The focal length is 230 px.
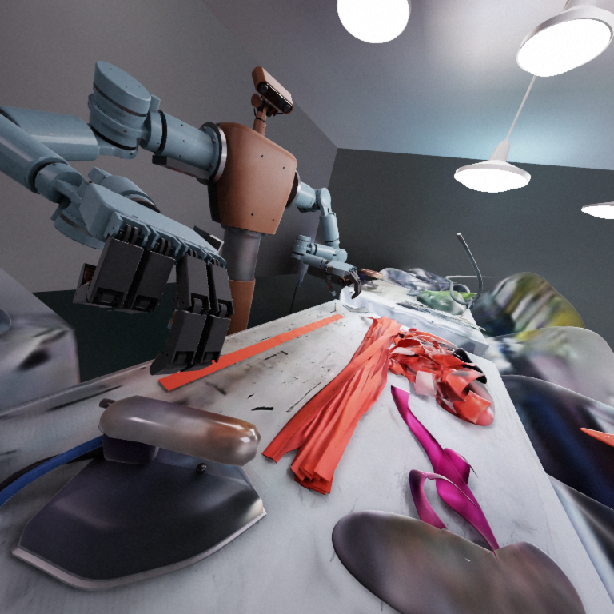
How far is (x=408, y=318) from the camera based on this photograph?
114.5 centimetres

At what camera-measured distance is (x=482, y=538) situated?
11.50 inches

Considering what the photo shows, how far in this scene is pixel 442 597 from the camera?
22.1cm

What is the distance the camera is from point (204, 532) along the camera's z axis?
0.692ft

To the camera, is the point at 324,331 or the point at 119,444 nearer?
the point at 119,444

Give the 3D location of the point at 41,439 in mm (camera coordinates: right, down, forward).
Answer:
(-315, 157, 275)

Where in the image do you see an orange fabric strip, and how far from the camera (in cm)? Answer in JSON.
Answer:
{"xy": [279, 340], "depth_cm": 63.7}

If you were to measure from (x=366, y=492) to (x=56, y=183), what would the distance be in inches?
23.65

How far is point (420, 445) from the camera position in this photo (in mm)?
408

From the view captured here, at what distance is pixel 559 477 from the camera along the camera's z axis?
2.752 feet

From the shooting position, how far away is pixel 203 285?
21.3 centimetres

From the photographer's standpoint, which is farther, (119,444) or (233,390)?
(233,390)

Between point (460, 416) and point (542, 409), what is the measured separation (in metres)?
0.828

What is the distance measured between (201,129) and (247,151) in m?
0.142

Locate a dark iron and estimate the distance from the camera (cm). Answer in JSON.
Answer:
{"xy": [91, 535], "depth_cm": 18.7}

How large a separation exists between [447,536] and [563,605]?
4.42 inches

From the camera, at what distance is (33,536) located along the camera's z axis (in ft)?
0.615

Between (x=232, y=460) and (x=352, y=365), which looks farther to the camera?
(x=352, y=365)

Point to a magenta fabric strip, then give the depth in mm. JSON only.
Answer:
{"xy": [468, 506], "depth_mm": 313}

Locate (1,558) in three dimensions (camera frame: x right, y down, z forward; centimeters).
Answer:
(-24.7, 20.4, 18.8)
